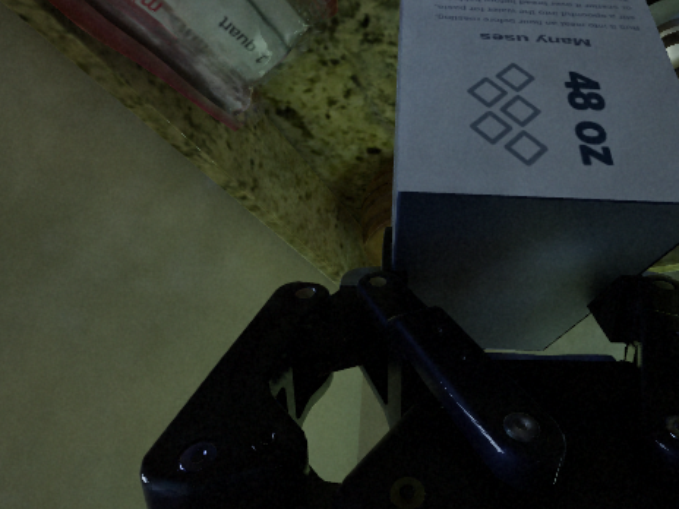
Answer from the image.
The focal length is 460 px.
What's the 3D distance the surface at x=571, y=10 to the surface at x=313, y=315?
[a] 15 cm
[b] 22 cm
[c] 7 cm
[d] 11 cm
[d]
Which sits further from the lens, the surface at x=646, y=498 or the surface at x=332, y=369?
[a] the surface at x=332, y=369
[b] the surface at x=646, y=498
[a]
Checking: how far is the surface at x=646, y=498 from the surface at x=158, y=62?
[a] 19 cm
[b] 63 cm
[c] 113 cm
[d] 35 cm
[d]
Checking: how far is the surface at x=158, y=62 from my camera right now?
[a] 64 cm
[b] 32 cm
[b]
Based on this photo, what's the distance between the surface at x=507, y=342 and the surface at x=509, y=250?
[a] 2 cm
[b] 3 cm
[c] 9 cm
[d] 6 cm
[c]
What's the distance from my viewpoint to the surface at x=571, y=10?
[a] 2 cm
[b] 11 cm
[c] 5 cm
[b]
